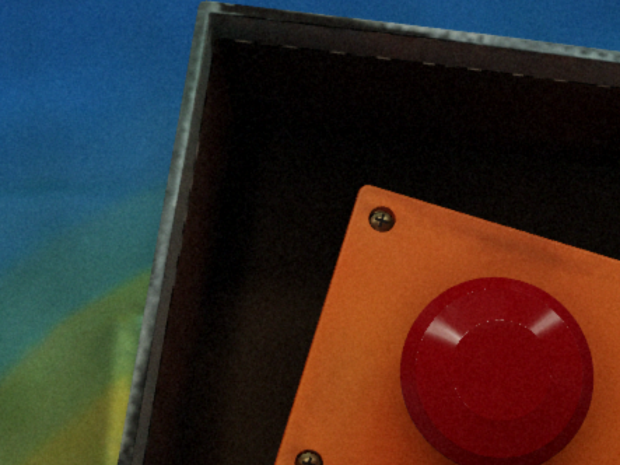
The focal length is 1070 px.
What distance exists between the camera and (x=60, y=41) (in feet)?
1.098

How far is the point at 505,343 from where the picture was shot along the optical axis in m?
0.217

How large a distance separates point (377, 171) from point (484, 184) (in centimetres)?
3.2

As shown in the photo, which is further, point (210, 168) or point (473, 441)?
point (210, 168)

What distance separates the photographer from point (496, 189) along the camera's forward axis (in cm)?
31.7

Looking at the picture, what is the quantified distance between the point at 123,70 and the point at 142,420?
13.8 cm

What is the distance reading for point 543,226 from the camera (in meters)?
0.314

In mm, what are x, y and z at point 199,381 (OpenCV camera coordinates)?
(-31, 42, 302)

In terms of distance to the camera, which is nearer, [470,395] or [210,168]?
[470,395]

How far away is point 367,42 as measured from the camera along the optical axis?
0.843 feet

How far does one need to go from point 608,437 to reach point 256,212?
124mm

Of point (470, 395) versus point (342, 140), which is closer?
point (470, 395)

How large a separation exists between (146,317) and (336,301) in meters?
0.043

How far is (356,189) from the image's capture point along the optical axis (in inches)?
12.45

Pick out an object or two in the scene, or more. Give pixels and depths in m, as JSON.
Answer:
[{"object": "orange button box", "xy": [522, 345], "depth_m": 0.217}]

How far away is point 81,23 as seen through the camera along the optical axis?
336 mm

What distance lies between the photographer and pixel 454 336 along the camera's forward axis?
218mm

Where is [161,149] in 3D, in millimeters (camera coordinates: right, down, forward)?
(-45, -25, 325)
